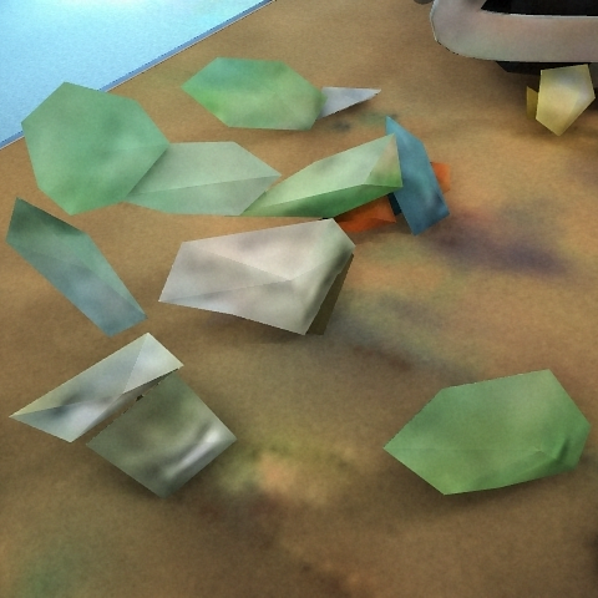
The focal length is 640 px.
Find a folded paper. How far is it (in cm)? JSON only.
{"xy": [173, 434], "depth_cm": 22.7}
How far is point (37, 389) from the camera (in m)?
0.285
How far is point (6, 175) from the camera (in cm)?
42.8
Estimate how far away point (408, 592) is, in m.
0.197
